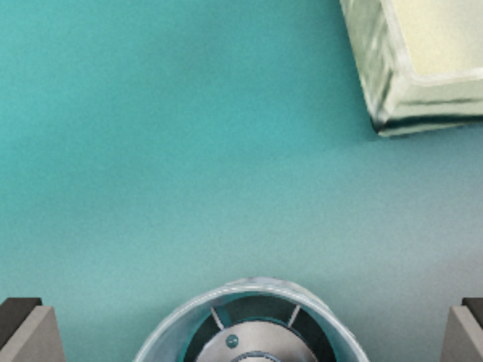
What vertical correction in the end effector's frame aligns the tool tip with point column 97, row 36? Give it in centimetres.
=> It's 5.8 centimetres up in the gripper's frame.
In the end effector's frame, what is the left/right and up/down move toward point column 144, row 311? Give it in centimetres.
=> You'd move 3.8 centimetres left and 2.6 centimetres down.
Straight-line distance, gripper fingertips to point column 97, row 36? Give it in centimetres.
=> Roughly 14.6 centimetres.
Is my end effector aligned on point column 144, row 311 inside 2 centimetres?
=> no
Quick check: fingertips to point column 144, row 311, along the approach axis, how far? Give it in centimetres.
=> 4.3 centimetres from the fingertips.
